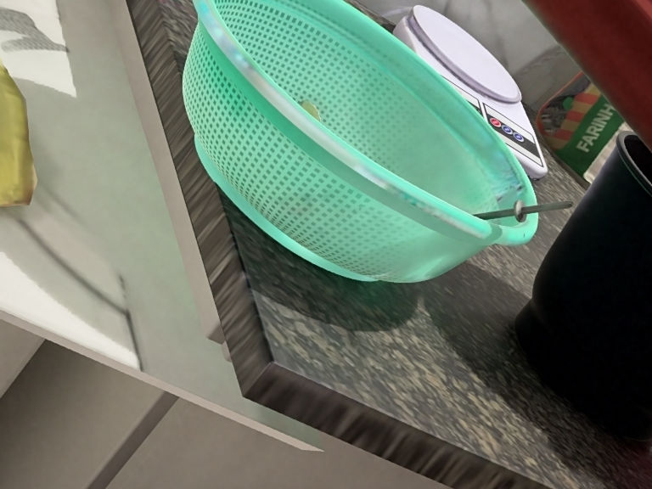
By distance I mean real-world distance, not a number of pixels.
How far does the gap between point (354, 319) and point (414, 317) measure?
0.267ft

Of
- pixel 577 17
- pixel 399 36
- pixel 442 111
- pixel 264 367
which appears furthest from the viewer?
pixel 399 36

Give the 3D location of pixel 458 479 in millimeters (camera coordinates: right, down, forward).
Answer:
(85, 151, 1088)

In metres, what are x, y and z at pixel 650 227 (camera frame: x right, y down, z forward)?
(0.228, -0.012, 1.189)

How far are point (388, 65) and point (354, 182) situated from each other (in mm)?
264

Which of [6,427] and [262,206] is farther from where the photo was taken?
[6,427]

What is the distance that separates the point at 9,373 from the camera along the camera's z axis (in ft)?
3.983

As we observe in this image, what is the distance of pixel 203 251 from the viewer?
1.123 meters

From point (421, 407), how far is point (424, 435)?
0.027m

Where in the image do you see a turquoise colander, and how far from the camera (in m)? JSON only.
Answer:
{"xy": [406, 141], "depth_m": 1.310}

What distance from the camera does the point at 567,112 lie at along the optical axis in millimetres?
1792

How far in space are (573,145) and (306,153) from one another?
752 millimetres

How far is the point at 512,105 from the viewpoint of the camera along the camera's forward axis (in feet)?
5.658

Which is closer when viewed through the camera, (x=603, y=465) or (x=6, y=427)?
(x=603, y=465)

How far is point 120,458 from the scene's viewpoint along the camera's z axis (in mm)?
1177

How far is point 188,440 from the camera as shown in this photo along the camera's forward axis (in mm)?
1159

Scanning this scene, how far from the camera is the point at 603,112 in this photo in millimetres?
1760

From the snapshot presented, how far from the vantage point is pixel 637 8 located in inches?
27.32
